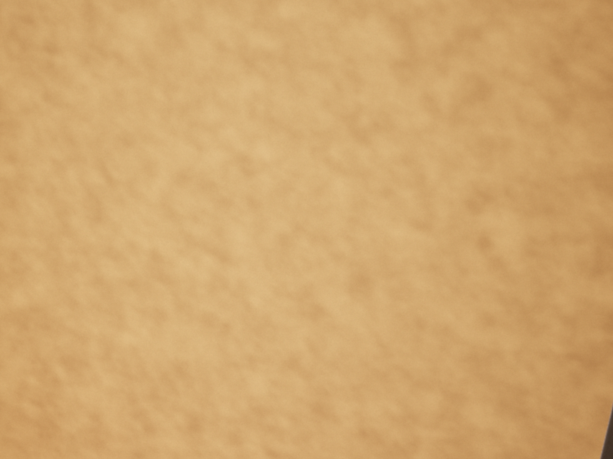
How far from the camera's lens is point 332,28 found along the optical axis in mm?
417

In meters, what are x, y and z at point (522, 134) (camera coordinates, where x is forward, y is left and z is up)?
(0.414, -0.038, 0.017)

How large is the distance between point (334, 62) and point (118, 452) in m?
0.127

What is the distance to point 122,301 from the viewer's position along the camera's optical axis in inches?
18.98

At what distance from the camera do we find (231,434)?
19.31 inches

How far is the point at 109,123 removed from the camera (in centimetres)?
45.5

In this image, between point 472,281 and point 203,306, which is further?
point 203,306

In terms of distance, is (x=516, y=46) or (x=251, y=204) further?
(x=251, y=204)

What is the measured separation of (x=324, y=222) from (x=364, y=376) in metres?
0.037

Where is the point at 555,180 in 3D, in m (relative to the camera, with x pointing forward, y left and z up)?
(0.417, -0.044, 0.009)

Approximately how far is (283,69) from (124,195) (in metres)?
0.053

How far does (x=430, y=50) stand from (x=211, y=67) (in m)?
0.046

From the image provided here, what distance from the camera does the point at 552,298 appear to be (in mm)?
434

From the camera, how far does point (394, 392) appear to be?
46.3 centimetres

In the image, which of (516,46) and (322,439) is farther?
(322,439)

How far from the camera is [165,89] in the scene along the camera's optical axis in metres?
0.443

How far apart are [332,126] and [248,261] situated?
4.1cm

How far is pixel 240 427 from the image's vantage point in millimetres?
488

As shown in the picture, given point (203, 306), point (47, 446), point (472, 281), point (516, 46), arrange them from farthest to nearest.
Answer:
point (47, 446), point (203, 306), point (472, 281), point (516, 46)

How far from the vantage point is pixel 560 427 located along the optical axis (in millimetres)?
452

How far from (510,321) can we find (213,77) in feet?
0.234

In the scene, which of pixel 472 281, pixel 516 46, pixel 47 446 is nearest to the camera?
pixel 516 46

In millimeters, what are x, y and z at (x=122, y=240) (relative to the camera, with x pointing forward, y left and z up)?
(472, 37, -2)
